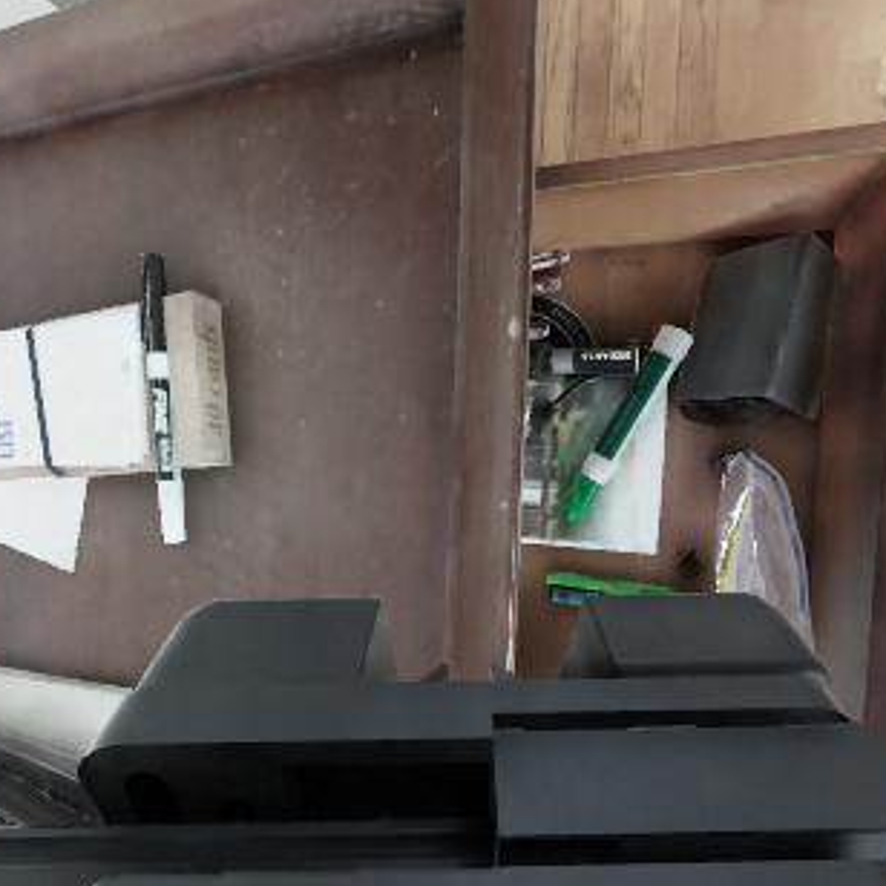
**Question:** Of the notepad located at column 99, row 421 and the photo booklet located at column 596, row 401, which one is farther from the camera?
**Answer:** the photo booklet

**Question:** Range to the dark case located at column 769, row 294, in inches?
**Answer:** about 9.5in

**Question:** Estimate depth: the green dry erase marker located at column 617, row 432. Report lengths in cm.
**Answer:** about 28.1cm

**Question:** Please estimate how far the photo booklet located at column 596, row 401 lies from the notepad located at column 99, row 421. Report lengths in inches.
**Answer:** about 10.3in

